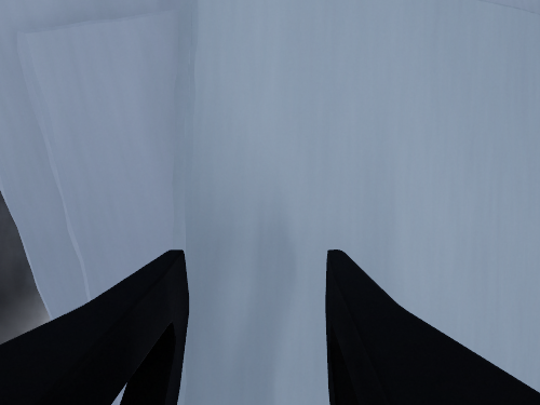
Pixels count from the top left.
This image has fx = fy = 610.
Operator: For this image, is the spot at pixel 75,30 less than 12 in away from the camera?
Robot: Yep
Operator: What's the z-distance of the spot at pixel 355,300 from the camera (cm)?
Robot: 8.4 cm
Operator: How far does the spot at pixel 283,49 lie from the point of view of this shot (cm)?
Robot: 13.4 cm
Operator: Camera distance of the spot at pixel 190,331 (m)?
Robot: 0.126 m
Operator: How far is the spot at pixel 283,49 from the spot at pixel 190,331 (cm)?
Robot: 6.4 cm
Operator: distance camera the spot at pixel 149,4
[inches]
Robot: 5.6 in
